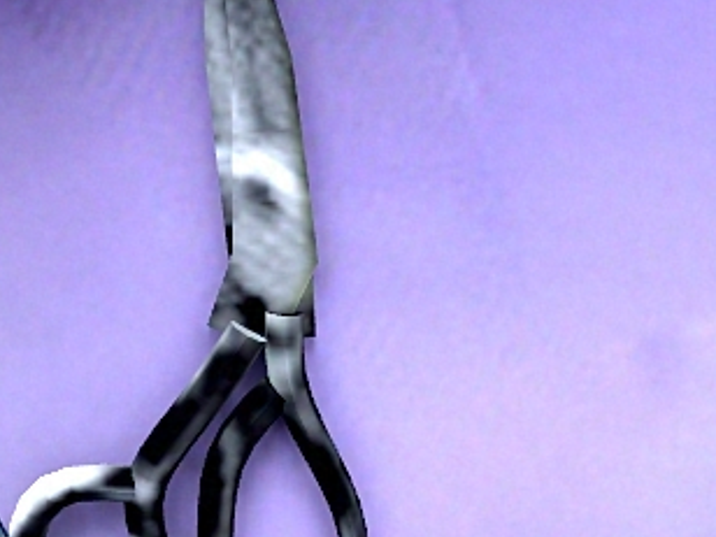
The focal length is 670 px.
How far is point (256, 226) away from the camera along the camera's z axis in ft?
0.475

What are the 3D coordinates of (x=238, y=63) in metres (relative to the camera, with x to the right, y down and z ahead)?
(-0.025, -0.046, 0.142)

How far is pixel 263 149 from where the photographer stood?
143 millimetres

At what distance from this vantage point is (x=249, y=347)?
141 millimetres

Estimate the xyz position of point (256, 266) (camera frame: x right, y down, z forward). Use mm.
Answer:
(-22, -1, 145)

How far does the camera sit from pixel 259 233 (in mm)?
145

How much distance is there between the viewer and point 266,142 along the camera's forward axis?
0.143 m

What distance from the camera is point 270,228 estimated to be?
0.475 ft

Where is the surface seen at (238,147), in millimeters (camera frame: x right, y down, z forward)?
(-26, -27, 144)

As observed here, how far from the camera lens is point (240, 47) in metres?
0.141

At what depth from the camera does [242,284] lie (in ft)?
0.478

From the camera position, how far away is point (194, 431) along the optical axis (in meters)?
0.141
